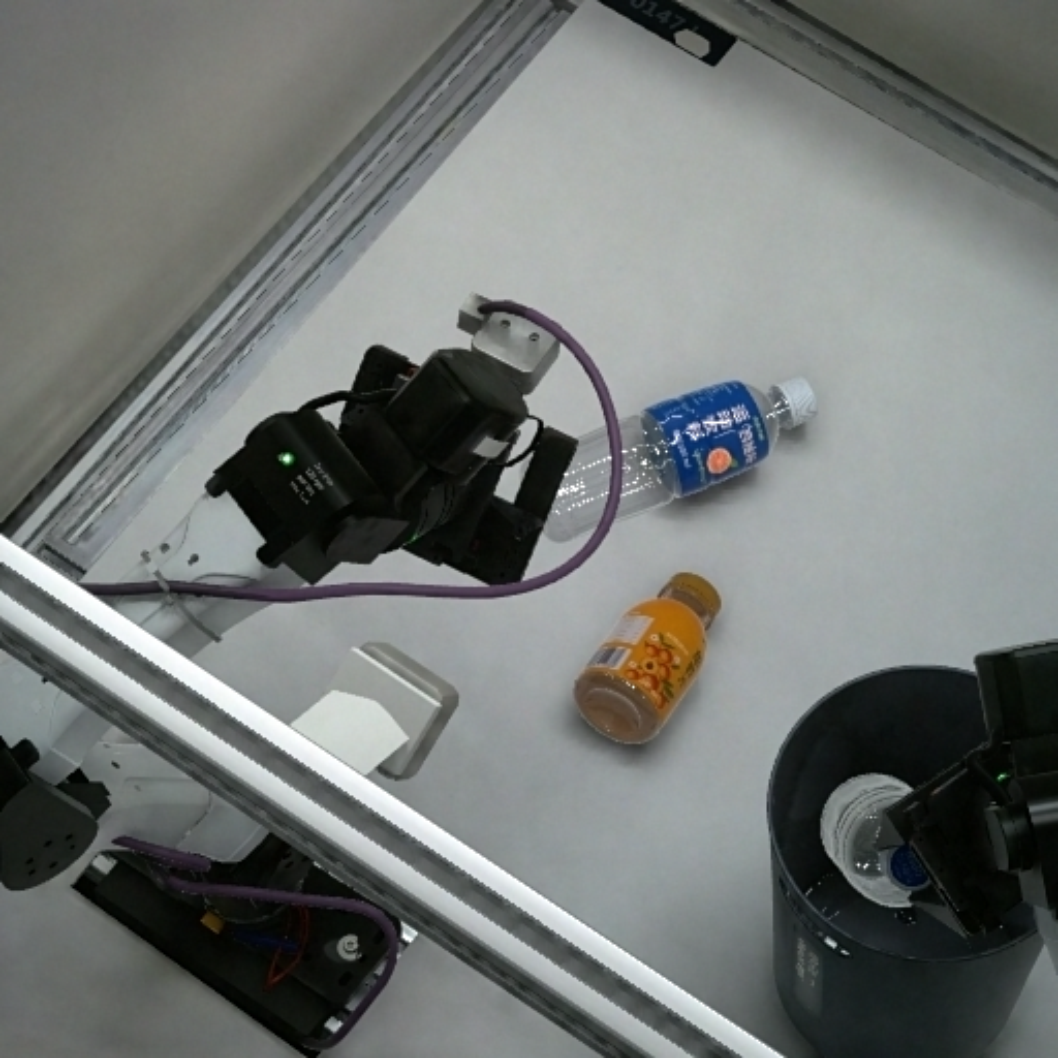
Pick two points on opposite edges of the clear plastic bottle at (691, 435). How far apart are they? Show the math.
Real size ~ 6.2 cm
Opposite edges: (676, 399), (711, 483)
Size in pixels = sqrt((711 - 676)**2 + (483 - 399)**2) = 91 px
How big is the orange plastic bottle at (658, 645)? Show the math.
Real size ~ 11.6 cm
Opposite edges: (599, 731), (696, 591)
Size in pixels = sqrt((696 - 599)**2 + (731 - 591)**2) = 170 px
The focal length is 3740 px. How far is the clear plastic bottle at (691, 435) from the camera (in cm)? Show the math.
Distance = focal length * real size / size in pixels = 3740 * 6.2 / 91 = 254.8 cm
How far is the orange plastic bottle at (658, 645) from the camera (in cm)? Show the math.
Distance = focal length * real size / size in pixels = 3740 * 11.6 / 170 = 255.2 cm
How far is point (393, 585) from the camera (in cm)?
200.0
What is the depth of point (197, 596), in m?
2.011
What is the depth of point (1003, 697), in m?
1.901
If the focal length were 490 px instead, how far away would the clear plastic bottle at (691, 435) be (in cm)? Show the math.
Distance = focal length * real size / size in pixels = 490 * 6.2 / 91 = 33.4 cm
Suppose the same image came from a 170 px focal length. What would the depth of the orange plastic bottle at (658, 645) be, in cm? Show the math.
Distance = focal length * real size / size in pixels = 170 * 11.6 / 170 = 11.6 cm
